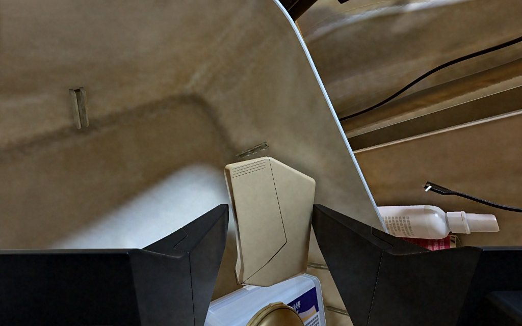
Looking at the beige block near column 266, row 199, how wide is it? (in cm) approx. 4.1 centimeters
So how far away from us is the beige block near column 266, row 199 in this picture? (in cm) approx. 9.9 centimeters
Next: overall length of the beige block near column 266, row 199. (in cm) approx. 6.2 centimeters
